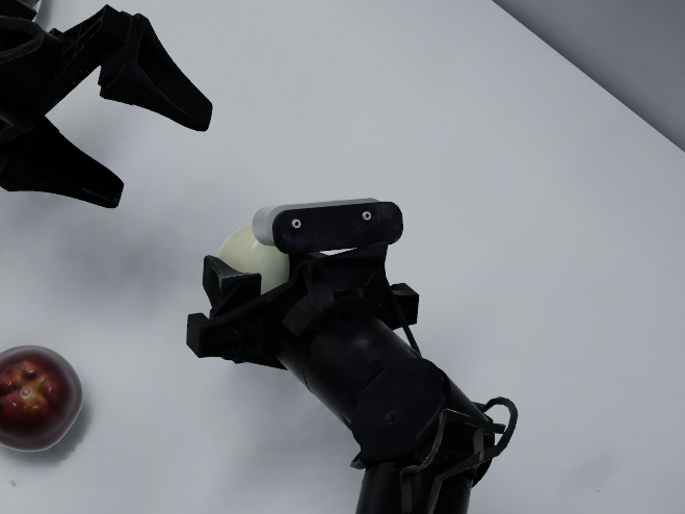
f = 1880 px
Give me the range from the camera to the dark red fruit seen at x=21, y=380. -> Looking through the camera, the dark red fruit seen at x=21, y=380 is about 1.24 m away.
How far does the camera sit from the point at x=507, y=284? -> The camera's distance to the point at x=507, y=284 comes out to 1.35 m.
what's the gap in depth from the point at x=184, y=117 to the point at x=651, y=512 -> The depth offset of the point at x=651, y=512 relative to the point at x=184, y=117 is 0.23 m.
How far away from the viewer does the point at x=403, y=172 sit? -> Relative to the camera, the point at x=403, y=172 sits at a depth of 1.37 m.
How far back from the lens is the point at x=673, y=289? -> The picture puts the point at x=673, y=289 at a depth of 1.36 m.
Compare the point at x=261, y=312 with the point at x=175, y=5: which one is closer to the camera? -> Between the point at x=175, y=5 and the point at x=261, y=312, the nearer to the camera turns out to be the point at x=261, y=312.
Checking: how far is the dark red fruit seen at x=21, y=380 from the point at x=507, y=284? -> The Euclidean distance from the dark red fruit seen at x=21, y=380 to the point at x=507, y=284 measures 0.36 m.
